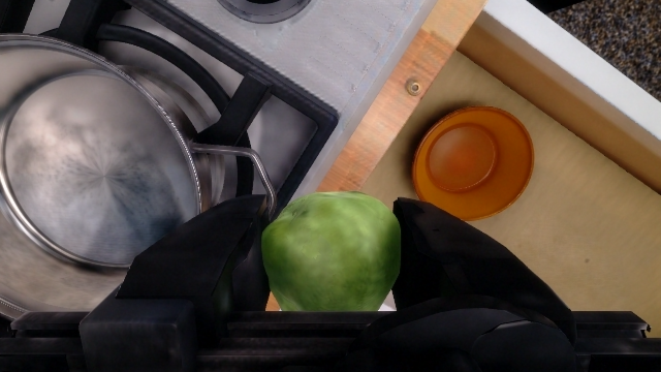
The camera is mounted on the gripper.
**The spot at pixel column 481, row 145 and the green vegetable located at column 359, row 244: which is further from the camera?
Options: the spot at pixel column 481, row 145 | the green vegetable located at column 359, row 244**
the spot at pixel column 481, row 145

**depth of the orange round container located at column 460, row 157
Options: 0.54 metres | 2.23 metres | 1.10 metres | 0.26 metres**
0.26 metres

**How far are the green vegetable located at column 359, row 244 and the orange round container located at column 460, row 157 from each other?
Options: 0.11 metres | 0.21 metres**
0.21 metres

**If you measured from the camera, would the spot at pixel column 249, row 173 or the spot at pixel column 406, row 275 be closer?
Options: the spot at pixel column 406, row 275 | the spot at pixel column 249, row 173**
the spot at pixel column 406, row 275

**Who's closer to the camera, the spot at pixel column 500, row 140 or the spot at pixel column 69, row 250?
Options: the spot at pixel column 69, row 250 | the spot at pixel column 500, row 140**
the spot at pixel column 69, row 250

**Are the camera and the spot at pixel column 450, row 244 separated by more than 0.2 metres?
Options: Yes | No**
No

**distance camera the spot at pixel column 111, row 193
Options: 0.24 metres | 0.15 metres | 0.09 metres**
0.15 metres

